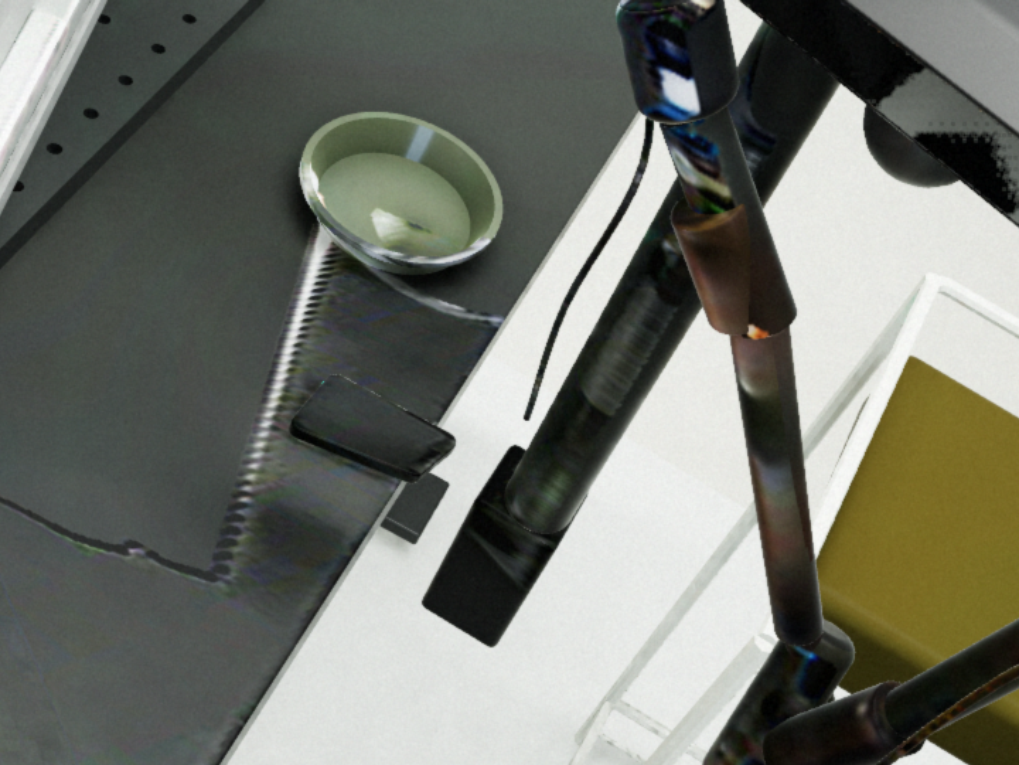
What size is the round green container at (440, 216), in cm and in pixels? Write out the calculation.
Actual size ≈ 8.2 cm
Edges: (305, 147), (492, 240)
Size in pixels = sqrt((492 - 305)^2 + (240 - 147)^2) = 209 px
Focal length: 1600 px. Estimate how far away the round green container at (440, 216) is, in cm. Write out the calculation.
Depth = focal length * actual size / size in pixels = 1600 * 8.2 / 209 = 62.8 cm
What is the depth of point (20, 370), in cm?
54.1
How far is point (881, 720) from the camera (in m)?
0.481
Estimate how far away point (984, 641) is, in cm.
45.3
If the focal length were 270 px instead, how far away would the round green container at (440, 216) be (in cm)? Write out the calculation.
Depth = focal length * actual size / size in pixels = 270 * 8.2 / 209 = 10.6 cm
